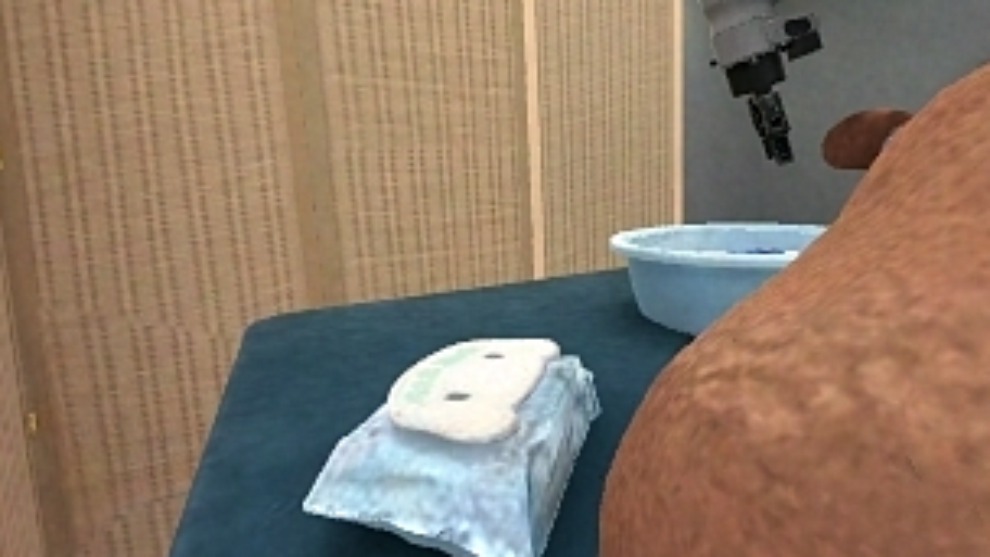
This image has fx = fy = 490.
A grasp on the light blue wet wipes pack near 464,431 requires a jaw opening of about 9.8 cm.
Judging by eye, the light blue wet wipes pack near 464,431 is 21.3 cm from the camera.
